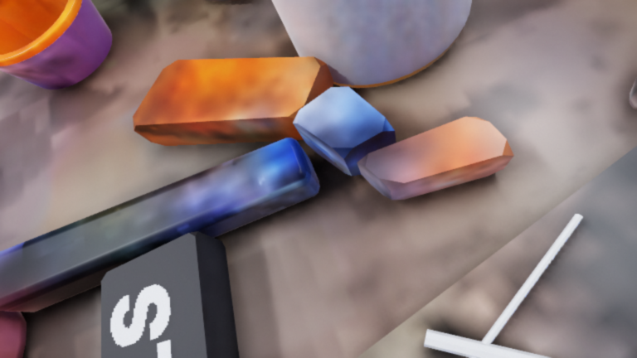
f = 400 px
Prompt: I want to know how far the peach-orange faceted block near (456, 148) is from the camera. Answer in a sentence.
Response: Along the camera's viewing axis, the peach-orange faceted block near (456, 148) is 11.0 cm out.

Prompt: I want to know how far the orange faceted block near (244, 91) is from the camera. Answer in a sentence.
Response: Along the camera's viewing axis, the orange faceted block near (244, 91) is 13.6 cm out.

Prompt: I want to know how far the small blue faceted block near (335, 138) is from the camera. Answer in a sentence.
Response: Along the camera's viewing axis, the small blue faceted block near (335, 138) is 11.5 cm out.

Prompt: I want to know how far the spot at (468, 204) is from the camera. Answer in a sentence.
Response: Along the camera's viewing axis, the spot at (468, 204) is 12.4 cm out.

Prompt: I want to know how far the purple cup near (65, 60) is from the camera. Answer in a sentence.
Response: Along the camera's viewing axis, the purple cup near (65, 60) is 17.0 cm out.

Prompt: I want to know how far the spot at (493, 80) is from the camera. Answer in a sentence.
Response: Along the camera's viewing axis, the spot at (493, 80) is 13.6 cm out.

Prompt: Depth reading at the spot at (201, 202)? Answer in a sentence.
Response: In this image, the depth of the spot at (201, 202) is roughly 12.6 cm.

